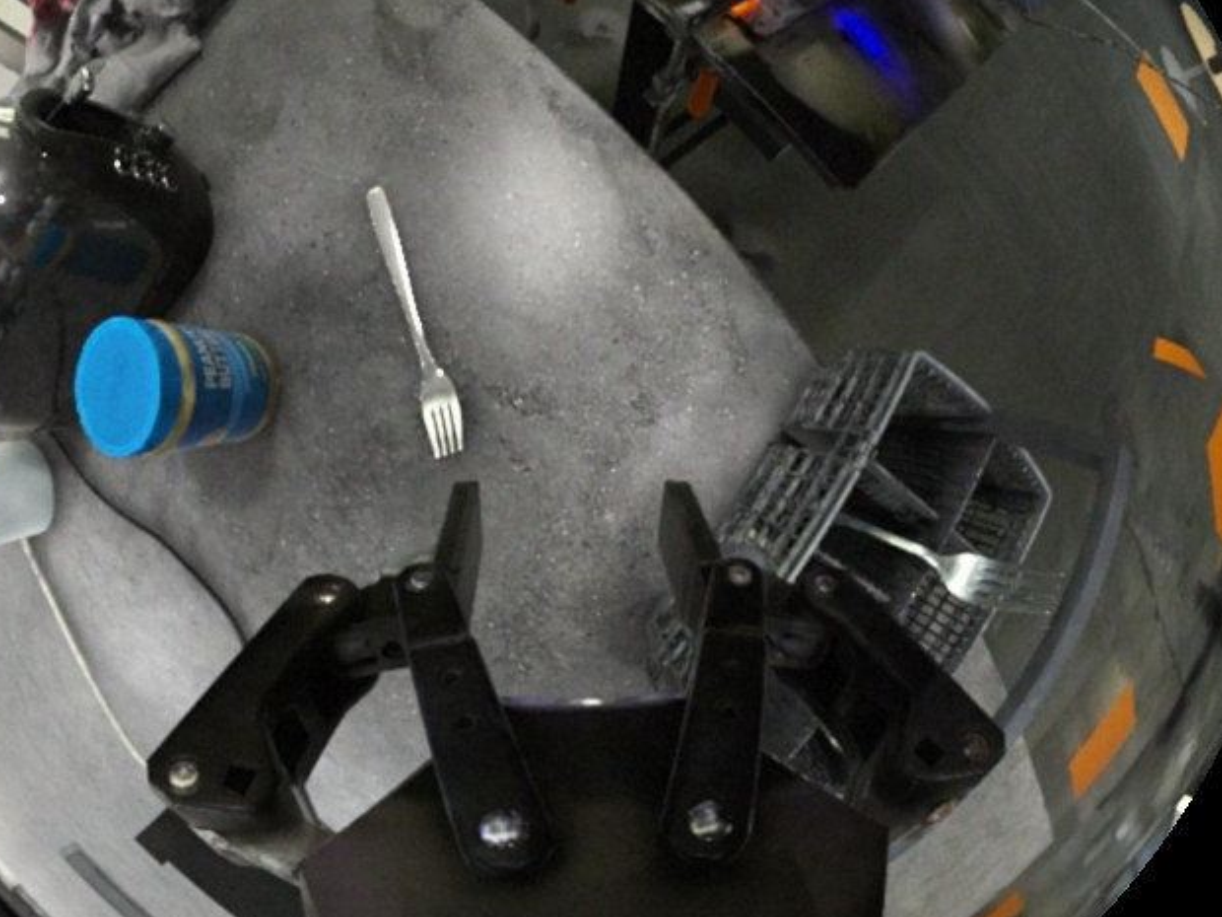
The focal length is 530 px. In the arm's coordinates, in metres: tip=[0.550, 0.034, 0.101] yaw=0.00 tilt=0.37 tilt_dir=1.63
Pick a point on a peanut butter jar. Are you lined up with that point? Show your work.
Peanut butter jar: pixel (245, 393)
Where the gripper would land: (561, 442)
Offset right in the picture: about -0.192 m
Offset up in the picture: about 0.030 m
Picture right, in the arm's axes = (cos(yaw), sin(yaw)) = (cos(0.00), sin(0.00)) = (1.000, 0.000)
Picture up, in the arm's axes = (-sin(yaw), cos(yaw)) = (0.000, 1.000)
Move = offset right * picture right + offset up * picture up = -0.192 * (1.000, 0.000) + 0.030 * (0.000, 1.000) = (-0.192, 0.030) m
Goal = tip + move = (0.550, 0.034) + (-0.192, 0.030) = (0.358, 0.064) m
Distance to move = sqrt((-0.192)^2 + 0.030^2) = 0.194 m
Lined up (within 0.02 m)? 0.194 >= 0.02, so no
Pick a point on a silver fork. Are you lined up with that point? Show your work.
Silver fork: pixel (434, 383)
Where the gripper would land: (561, 442)
Offset right in the picture: about -0.079 m
Offset up in the picture: about 0.036 m
Picture right, in the arm's axes = (cos(yaw), sin(yaw)) = (cos(0.00), sin(0.00)) = (1.000, 0.000)
Picture up, in the arm's axes = (-sin(yaw), cos(yaw)) = (0.000, 1.000)
Move = offset right * picture right + offset up * picture up = -0.079 * (1.000, 0.000) + 0.036 * (0.000, 1.000) = (-0.079, 0.036) m
Goal = tip + move = (0.550, 0.034) + (-0.079, 0.036) = (0.471, 0.070) m
Distance to move = sqrt((-0.079)^2 + 0.036^2) = 0.087 m
Lined up (within 0.02 m)? 0.087 >= 0.02, so no
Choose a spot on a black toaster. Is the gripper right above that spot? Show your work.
Black toaster: pixel (28, 294)
Where the gripper would land: (561, 442)
Offset right in the picture: about -0.309 m
Offset up in the picture: about 0.089 m
Picture right, in the arm's axes = (cos(yaw), sin(yaw)) = (cos(0.00), sin(0.00)) = (1.000, 0.000)
Picture up, in the arm's axes = (-sin(yaw), cos(yaw)) = (0.000, 1.000)
Move = offset right * picture right + offset up * picture up = -0.309 * (1.000, 0.000) + 0.089 * (0.000, 1.000) = (-0.309, 0.089) m
Goal = tip + move = (0.550, 0.034) + (-0.309, 0.089) = (0.241, 0.123) m
Distance to move = sqrt((-0.309)^2 + 0.089^2) = 0.322 m
Lined up (within 0.02 m)? 0.322 >= 0.02, so no
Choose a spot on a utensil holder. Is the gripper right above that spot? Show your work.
Utensil holder: pixel (931, 450)
Where the gripper would land: (561, 442)
Offset right in the picture: about 0.219 m
Offset up in the picture: about -0.002 m
Picture right, in the arm's axes = (cos(yaw), sin(yaw)) = (cos(0.00), sin(0.00)) = (1.000, 0.000)
Picture up, in the arm's axes = (-sin(yaw), cos(yaw)) = (0.000, 1.000)
Move = offset right * picture right + offset up * picture up = 0.219 * (1.000, 0.000) + (-0.002) * (0.000, 1.000) = (0.219, -0.002) m
Goal = tip + move = (0.550, 0.034) + (0.219, -0.002) = (0.769, 0.032) m
Distance to move = sqrt(0.219^2 + (-0.002)^2) = 0.219 m
Lined up (within 0.02 m)? 0.219 >= 0.02, so no
